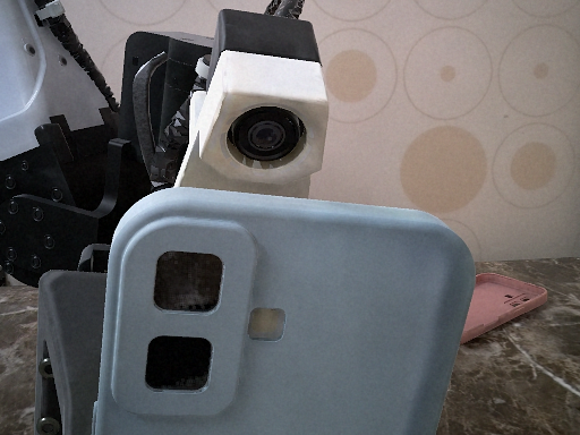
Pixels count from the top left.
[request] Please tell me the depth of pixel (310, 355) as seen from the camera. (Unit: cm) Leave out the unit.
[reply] 13.7
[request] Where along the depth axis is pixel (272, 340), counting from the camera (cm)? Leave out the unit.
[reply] 13.5
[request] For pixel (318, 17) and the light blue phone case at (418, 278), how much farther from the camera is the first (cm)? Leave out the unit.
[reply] 60.1
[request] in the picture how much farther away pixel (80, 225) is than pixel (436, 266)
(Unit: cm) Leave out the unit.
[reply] 16.2
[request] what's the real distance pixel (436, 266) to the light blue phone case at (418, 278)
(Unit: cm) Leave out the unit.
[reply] 0.4
